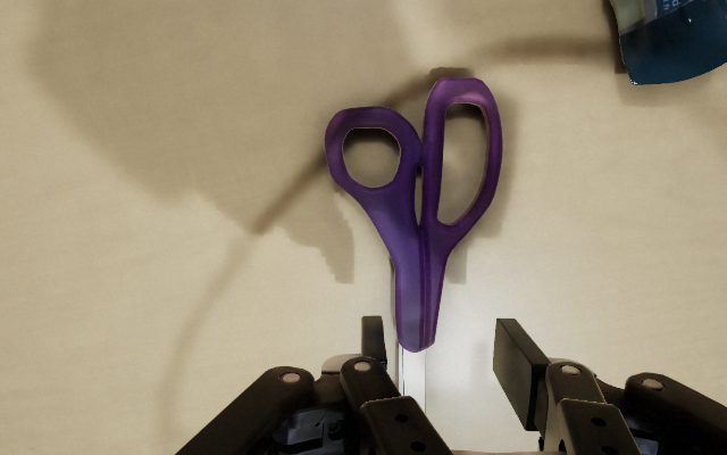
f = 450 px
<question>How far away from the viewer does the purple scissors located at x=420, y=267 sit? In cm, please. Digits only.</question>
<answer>19.1</answer>
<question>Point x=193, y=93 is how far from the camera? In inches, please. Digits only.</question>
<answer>7.3</answer>
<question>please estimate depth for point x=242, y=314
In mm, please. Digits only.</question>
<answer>205</answer>
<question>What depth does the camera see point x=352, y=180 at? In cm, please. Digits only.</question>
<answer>18.4</answer>
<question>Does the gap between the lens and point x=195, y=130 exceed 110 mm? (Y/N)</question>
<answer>Y</answer>
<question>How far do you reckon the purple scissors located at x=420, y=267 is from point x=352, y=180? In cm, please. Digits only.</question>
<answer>4.7</answer>
